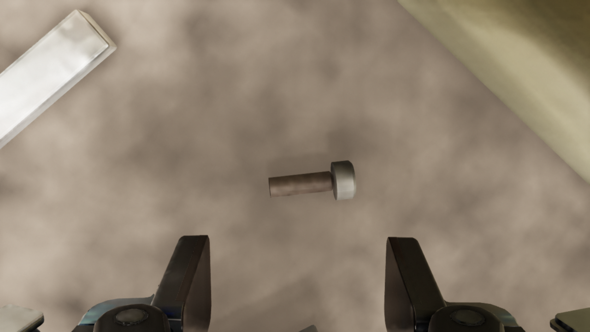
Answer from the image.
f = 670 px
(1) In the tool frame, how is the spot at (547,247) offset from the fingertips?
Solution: The TCP reaches the spot at (547,247) after a tool-frame translation of 3.3 inches to the right, 0.9 inches down and 2.6 inches forward.
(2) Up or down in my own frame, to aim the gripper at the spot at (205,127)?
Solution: In the gripper's own frame, the vertical direction toward the spot at (205,127) is up.
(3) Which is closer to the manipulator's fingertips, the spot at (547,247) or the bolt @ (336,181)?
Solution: Should be the bolt @ (336,181).
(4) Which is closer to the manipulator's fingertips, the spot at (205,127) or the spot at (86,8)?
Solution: Should be the spot at (205,127).
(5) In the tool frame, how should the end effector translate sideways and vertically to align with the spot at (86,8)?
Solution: Move the gripper 2.5 inches to the left and 2.3 inches up.
